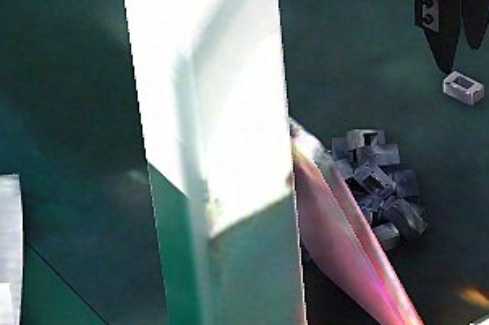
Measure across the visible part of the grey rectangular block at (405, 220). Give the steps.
Physical size: about 2.1 cm
Edges: (390, 204), (420, 235)
Apparent size = sqrt((420 - 390)^2 + (235 - 204)^2) = 43 px
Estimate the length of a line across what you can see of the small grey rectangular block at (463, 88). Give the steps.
Physical size: about 2.2 cm
Edges: (444, 79), (482, 98)
Apparent size = sqrt((482 - 444)^2 + (98 - 79)^2) = 42 px
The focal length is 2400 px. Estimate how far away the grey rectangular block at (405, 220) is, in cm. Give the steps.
Distance from the camera = focal length * physical size / apparent size = 2400 * 2.1 / 43 = 117.2 cm
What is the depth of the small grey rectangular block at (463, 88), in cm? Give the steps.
Distance from the camera = focal length * physical size / apparent size = 2400 * 2.2 / 42 = 125.7 cm
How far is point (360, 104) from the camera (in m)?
1.25
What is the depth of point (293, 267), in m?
1.03
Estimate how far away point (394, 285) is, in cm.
106.3
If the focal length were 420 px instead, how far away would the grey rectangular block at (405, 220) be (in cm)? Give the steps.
Distance from the camera = focal length * physical size / apparent size = 420 * 2.1 / 43 = 20.5 cm
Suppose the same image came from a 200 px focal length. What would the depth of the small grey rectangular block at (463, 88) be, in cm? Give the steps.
Distance from the camera = focal length * physical size / apparent size = 200 * 2.2 / 42 = 10.5 cm
